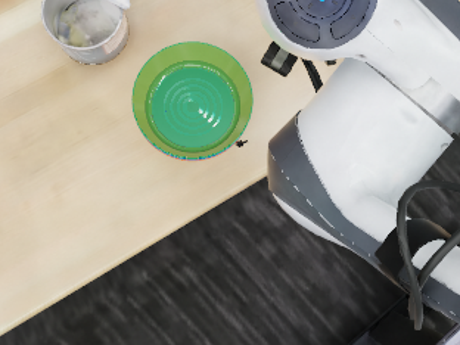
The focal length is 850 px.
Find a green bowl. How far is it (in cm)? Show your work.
Position in the image: (210, 84)
Endpoints: (150, 142), (234, 58)
Size in pixels = √((234 − 150)² + (142 − 58)²) = 119 px
Physical size ≈ 12.0 cm
Depth = focal length × physical size / size in pixels = 850 × 12.0 / 119 = 85.7 cm
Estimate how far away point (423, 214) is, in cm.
193.9
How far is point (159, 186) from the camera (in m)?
0.905
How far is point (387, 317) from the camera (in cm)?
183.2
